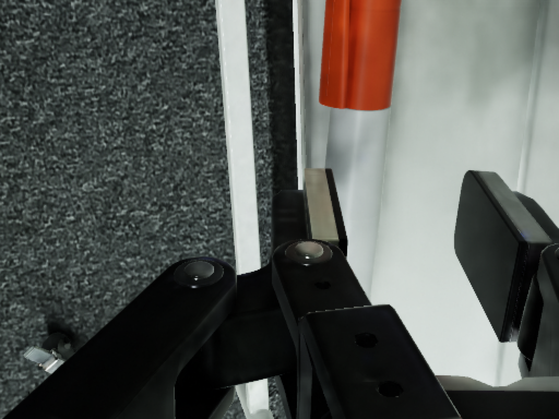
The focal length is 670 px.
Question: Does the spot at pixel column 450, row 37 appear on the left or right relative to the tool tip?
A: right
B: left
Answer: A

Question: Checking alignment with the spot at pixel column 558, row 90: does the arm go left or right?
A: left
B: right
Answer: B

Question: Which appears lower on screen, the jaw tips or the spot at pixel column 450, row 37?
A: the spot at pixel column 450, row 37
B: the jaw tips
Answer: B

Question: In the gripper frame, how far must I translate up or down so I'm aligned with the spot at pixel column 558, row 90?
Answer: 1.8 centimetres up

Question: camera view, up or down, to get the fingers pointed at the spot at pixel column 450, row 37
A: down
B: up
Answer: B

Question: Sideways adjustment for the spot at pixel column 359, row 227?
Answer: 0.5 centimetres left

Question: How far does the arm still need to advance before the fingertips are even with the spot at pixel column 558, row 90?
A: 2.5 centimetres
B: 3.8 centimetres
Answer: B

